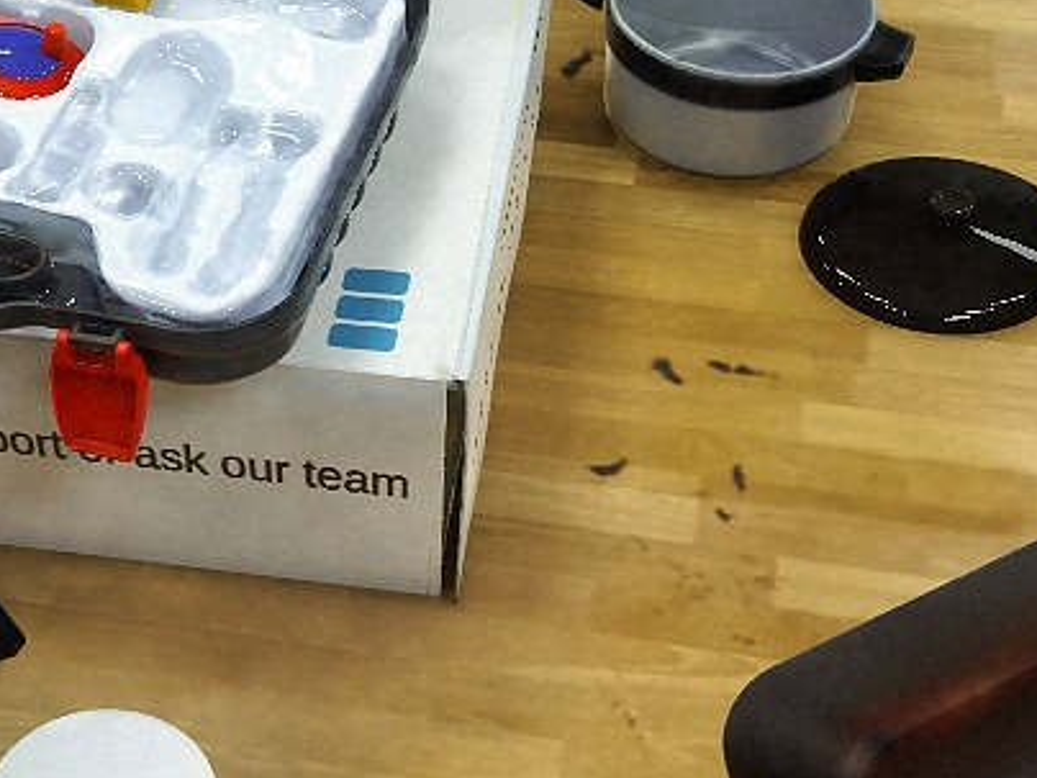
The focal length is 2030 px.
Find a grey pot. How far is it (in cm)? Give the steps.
Position in the image: (735, 26)
Opposite edges: (605, 59), (911, 59)
Apparent size = 911 - 605 = 306 px
Physical size ≈ 13.7 cm
Distance from the camera = focal length × physical size / apparent size = 2030 × 13.7 / 306 = 90.9 cm
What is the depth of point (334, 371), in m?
0.701
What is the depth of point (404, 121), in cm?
79.4
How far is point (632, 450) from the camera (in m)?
0.835
